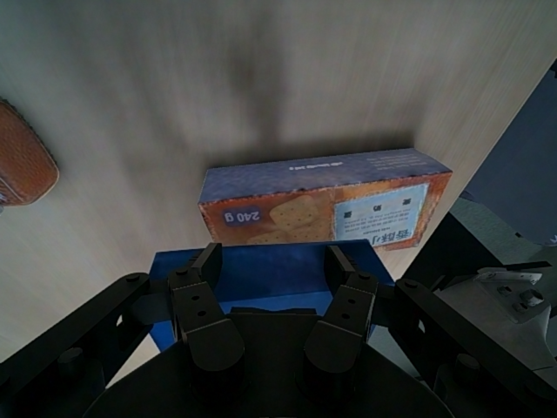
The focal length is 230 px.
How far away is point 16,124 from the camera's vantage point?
0.520 ft

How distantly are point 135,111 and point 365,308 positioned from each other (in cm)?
19.5

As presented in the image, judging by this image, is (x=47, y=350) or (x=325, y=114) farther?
(x=325, y=114)

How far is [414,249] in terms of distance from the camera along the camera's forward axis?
13.62 inches

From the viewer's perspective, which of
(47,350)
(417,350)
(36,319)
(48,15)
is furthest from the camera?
(36,319)

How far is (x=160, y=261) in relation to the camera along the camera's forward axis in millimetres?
152

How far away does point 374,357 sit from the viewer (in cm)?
6.5

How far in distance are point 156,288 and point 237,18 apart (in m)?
0.162

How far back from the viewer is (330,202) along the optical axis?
7.35 inches

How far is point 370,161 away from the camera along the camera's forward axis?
0.671ft

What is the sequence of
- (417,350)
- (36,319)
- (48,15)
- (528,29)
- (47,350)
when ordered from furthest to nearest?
(36,319) > (528,29) > (48,15) > (417,350) > (47,350)

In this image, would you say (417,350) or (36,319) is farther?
(36,319)

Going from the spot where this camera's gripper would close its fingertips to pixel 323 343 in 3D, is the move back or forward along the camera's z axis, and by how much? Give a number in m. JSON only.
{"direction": "back", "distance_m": 0.094}

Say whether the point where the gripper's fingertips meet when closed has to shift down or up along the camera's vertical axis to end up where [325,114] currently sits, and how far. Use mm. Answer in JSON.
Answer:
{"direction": "up", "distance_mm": 110}

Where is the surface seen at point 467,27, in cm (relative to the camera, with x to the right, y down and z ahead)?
(13.5, -12.9, 16.6)

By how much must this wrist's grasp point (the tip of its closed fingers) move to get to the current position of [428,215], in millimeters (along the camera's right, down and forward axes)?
(142, -26, 64)

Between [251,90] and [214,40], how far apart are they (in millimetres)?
37

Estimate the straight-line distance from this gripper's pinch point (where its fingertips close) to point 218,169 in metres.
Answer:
0.101

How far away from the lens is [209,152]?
0.660 ft

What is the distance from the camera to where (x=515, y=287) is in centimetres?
42.2

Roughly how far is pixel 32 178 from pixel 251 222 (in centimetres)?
15.8

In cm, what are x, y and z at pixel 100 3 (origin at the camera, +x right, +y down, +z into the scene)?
(-10.1, -11.7, 13.3)

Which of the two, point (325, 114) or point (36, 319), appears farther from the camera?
point (36, 319)

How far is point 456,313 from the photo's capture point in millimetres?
83

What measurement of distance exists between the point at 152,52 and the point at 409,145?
224 millimetres

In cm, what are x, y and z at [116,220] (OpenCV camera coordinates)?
(-16.4, 1.2, 23.5)
